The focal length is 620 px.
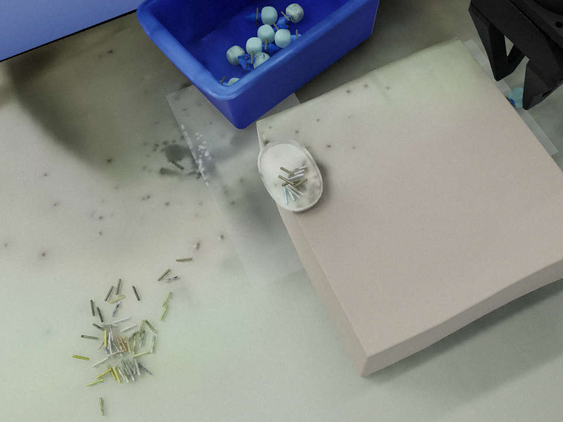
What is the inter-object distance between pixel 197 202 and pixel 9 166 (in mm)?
137

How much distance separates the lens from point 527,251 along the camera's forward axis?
0.319m

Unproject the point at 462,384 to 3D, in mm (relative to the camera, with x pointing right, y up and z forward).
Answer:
(102, -98, 349)

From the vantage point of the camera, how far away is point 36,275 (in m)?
0.390

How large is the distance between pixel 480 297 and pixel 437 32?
227mm

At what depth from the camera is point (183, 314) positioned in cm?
37.4

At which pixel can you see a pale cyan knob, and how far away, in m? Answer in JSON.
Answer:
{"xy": [268, 17], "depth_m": 0.454}

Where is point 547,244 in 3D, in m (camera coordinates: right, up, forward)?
(0.138, -0.017, 0.320)

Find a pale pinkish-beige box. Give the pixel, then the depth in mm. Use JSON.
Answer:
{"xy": [402, 150], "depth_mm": 348}

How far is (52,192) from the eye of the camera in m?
0.415

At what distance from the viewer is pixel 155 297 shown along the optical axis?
14.96 inches

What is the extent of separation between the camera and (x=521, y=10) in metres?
0.329

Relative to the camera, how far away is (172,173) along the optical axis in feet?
1.365

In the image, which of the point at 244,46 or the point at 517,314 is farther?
the point at 244,46

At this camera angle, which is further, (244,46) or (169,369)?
(244,46)

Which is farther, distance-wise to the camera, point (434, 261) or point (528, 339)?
point (528, 339)

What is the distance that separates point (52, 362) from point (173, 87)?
0.204 m

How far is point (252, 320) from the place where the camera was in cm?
37.1

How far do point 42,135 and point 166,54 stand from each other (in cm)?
11.5
